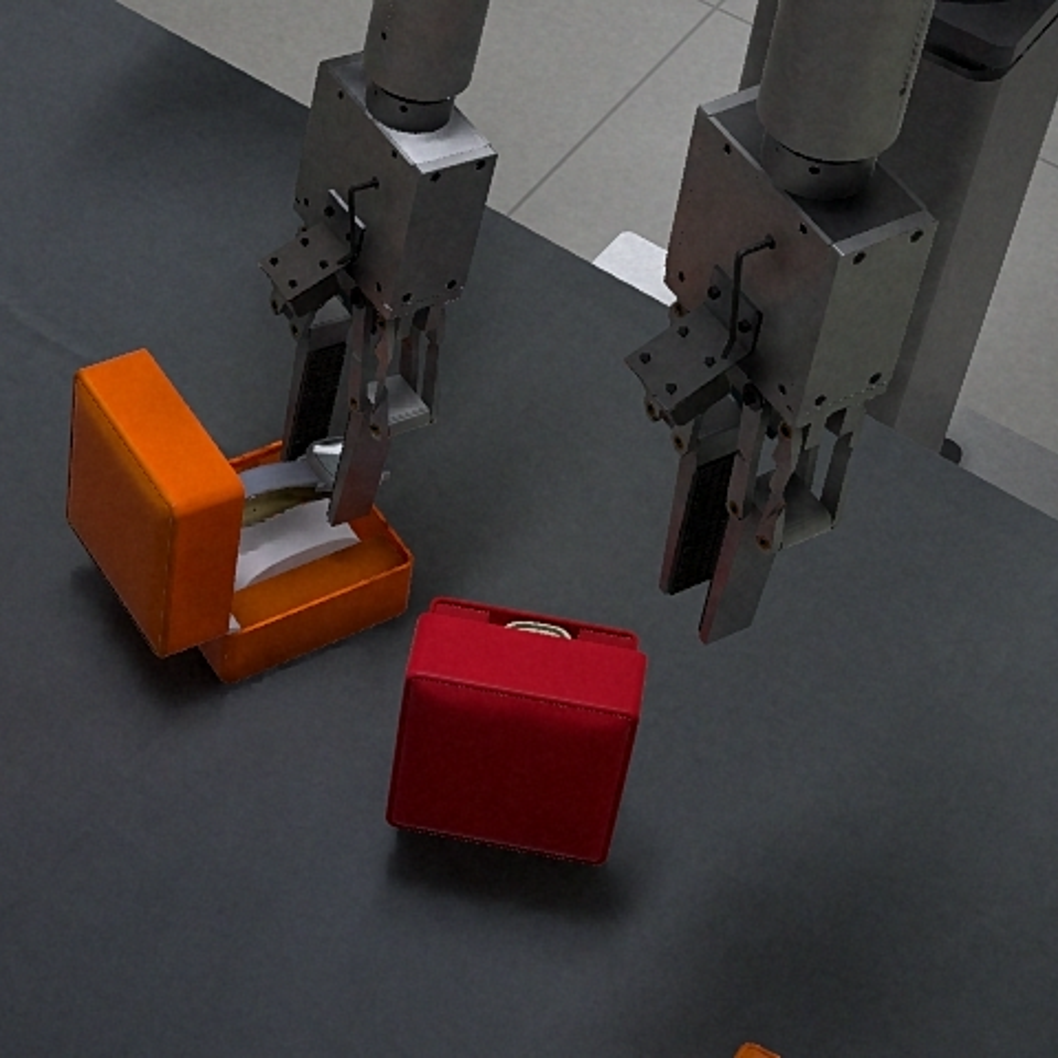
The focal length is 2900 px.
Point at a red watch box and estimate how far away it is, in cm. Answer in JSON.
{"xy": [514, 746], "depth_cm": 121.6}
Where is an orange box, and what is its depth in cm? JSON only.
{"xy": [133, 424], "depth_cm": 128.5}
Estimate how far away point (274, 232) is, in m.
1.580
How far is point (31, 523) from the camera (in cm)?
143.2
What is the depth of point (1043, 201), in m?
2.749
